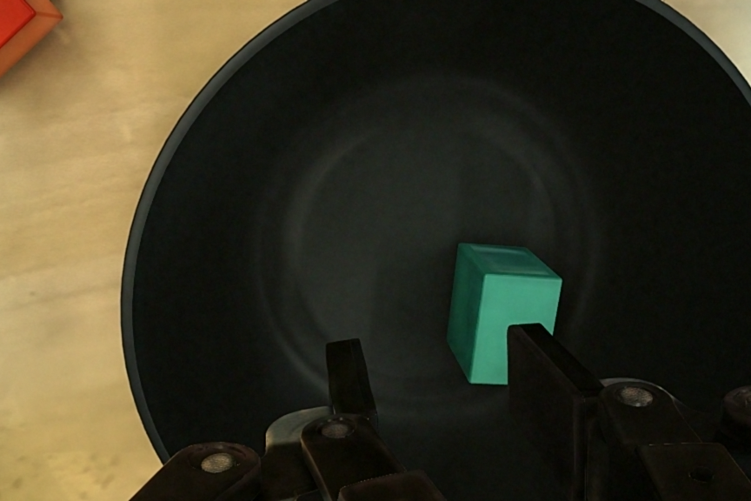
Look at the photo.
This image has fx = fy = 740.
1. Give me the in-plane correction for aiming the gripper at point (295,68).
left: 2.7 cm, up: 6.5 cm
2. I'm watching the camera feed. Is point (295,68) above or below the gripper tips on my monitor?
above
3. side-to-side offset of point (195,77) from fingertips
left: 5.5 cm
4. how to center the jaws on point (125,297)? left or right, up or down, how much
left: 6.8 cm, up: 1.5 cm
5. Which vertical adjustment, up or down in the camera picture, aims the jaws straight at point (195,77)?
up
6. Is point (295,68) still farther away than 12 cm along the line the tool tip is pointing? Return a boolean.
false
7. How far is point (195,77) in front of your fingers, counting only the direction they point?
8.2 cm
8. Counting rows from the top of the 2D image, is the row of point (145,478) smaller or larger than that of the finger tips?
larger
